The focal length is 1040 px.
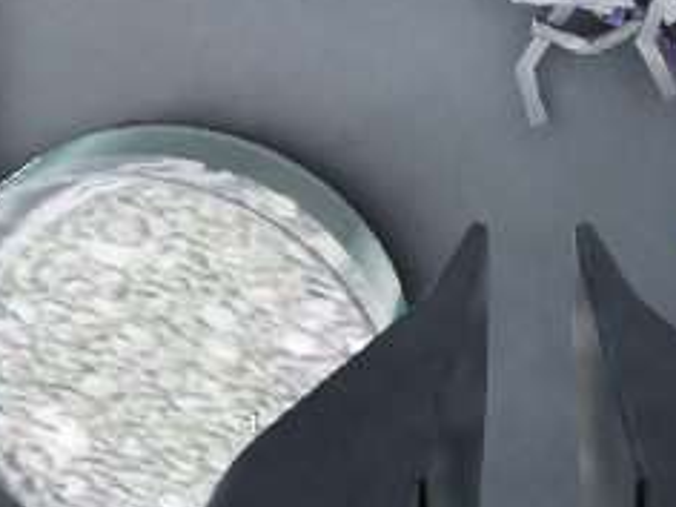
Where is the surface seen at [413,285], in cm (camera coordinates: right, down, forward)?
(1.9, 0.8, 25.3)

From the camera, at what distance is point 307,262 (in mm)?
236

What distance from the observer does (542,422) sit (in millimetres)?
264

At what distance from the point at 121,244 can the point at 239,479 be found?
0.142 m

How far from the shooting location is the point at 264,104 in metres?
0.240

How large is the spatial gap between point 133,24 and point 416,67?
0.062 metres

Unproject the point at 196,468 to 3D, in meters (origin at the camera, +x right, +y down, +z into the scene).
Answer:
(-0.032, 0.051, 0.265)

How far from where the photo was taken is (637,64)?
0.221 metres

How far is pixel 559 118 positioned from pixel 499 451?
9.1 centimetres

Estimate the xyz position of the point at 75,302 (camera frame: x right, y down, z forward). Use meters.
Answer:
(-0.057, 0.010, 0.250)

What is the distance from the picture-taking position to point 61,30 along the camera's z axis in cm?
24.1

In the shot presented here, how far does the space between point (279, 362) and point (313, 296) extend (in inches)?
0.76

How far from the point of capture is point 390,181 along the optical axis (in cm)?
24.3

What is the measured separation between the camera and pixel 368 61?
0.232 meters

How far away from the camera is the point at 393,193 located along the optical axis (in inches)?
9.61

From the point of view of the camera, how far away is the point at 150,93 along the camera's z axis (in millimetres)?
244
